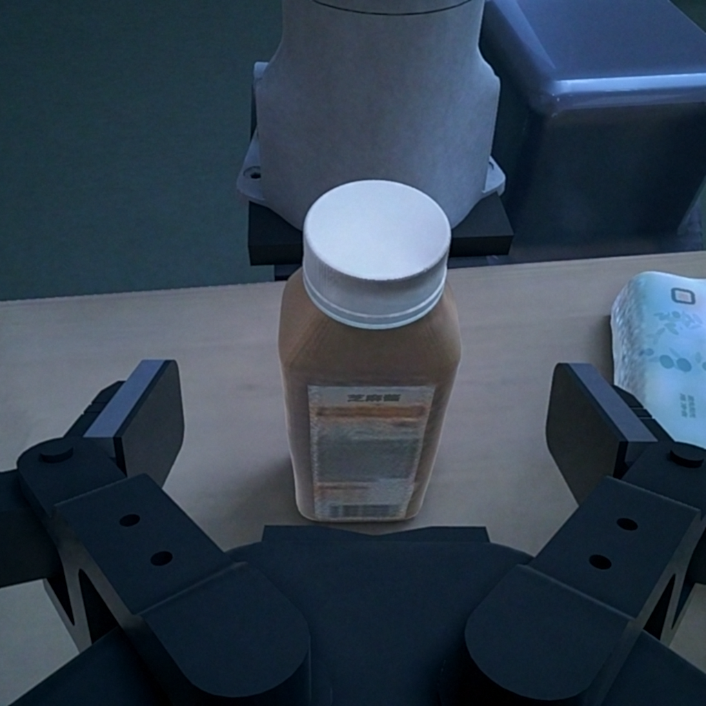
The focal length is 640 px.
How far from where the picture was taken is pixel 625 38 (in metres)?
0.57

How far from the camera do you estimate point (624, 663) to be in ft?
0.22

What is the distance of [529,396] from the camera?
1.143ft

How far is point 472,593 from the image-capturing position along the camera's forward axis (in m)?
0.08

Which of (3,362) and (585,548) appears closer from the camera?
(585,548)

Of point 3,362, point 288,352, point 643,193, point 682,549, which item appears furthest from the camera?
point 643,193

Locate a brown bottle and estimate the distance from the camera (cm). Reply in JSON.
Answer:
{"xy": [348, 454], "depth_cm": 24.0}

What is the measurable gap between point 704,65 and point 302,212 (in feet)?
1.27

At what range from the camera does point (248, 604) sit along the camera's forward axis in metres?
0.06

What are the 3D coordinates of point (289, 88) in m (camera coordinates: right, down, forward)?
(-0.036, -0.149, 0.360)

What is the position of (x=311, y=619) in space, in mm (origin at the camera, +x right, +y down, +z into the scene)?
(-5, 30, 72)

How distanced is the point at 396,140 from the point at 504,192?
0.27m

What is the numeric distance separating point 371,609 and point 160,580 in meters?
0.02

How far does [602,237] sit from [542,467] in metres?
0.39

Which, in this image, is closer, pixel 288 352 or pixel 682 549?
pixel 682 549

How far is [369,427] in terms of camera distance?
224 mm

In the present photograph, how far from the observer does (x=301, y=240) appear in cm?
40.4

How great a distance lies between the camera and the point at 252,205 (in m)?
0.42
